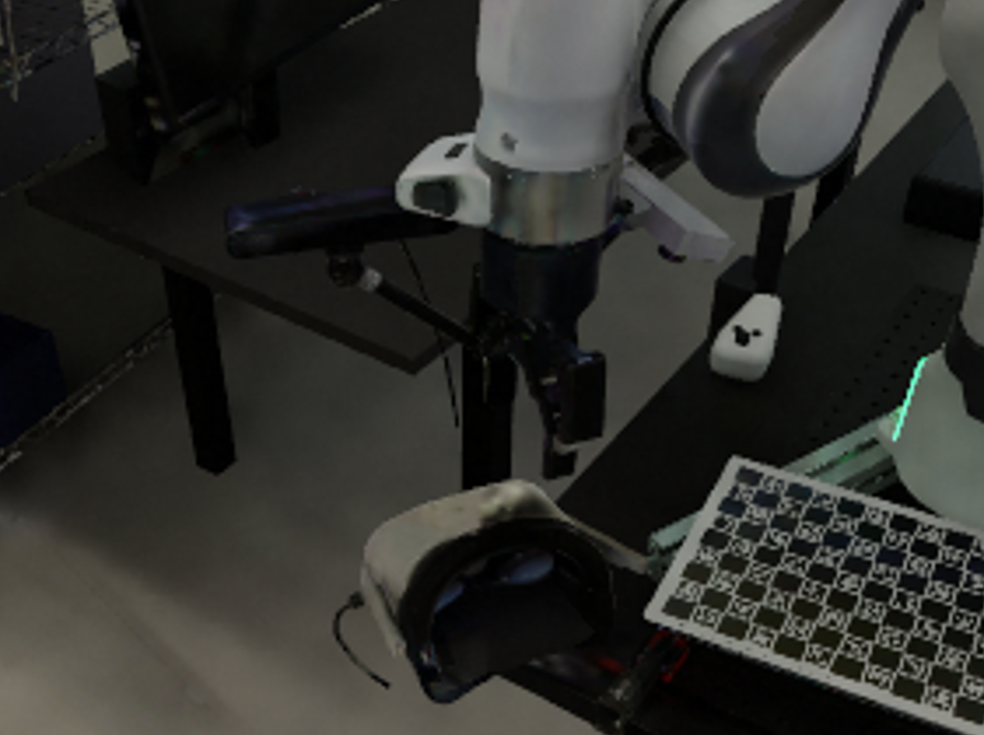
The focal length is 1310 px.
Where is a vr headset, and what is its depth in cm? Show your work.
Position in the image: (502, 589)
Opposite edges: (471, 490), (538, 657)
Size in pixels = √((538 − 471)² + (657 − 490)²) = 180 px
Real size ≈ 13.5 cm
Distance = focal length × real size ÷ size in pixels = 1310 × 13.5 ÷ 180 = 98.2 cm
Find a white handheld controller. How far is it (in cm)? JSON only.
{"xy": [740, 337], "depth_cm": 119.9}
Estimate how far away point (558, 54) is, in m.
0.691
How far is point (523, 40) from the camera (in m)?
0.692
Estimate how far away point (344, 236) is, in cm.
96.0
